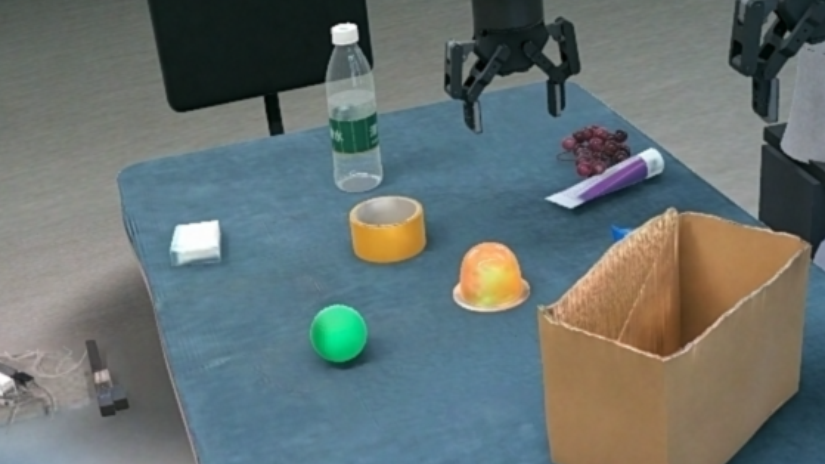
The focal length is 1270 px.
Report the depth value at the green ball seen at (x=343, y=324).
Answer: 131 centimetres.
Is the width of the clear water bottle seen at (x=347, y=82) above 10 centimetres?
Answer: No.
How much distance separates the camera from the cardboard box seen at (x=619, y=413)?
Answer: 106 centimetres.
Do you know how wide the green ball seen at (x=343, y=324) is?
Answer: 6 centimetres.
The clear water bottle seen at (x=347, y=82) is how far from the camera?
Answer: 162 centimetres.
